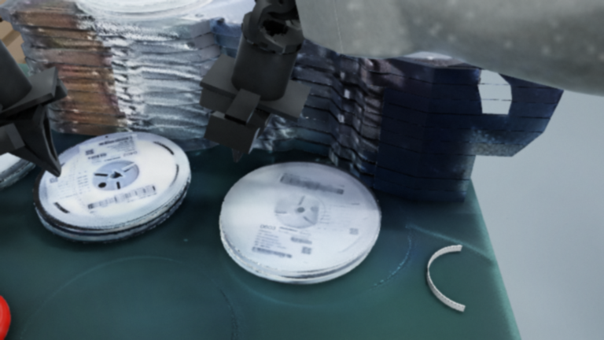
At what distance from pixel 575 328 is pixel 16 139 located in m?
1.336

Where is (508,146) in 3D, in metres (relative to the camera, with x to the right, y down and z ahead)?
(0.225, -0.025, 0.589)

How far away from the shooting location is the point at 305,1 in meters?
0.421

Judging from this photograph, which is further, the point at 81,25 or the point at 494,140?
the point at 81,25

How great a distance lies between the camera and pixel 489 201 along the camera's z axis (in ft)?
5.560

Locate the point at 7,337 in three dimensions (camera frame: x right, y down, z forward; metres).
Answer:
(-0.273, 0.155, 0.501)

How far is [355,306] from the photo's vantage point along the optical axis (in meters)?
0.529

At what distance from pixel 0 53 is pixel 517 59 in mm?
457

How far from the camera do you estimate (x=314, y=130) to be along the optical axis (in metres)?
0.697

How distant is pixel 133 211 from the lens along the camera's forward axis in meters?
0.593

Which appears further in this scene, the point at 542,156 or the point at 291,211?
the point at 542,156

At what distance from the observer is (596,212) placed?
1658 millimetres

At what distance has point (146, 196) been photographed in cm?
61.2

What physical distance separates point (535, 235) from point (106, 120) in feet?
4.271

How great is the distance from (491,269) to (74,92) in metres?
0.551

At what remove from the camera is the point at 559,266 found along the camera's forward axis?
1494mm

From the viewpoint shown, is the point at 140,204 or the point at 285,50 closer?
the point at 285,50
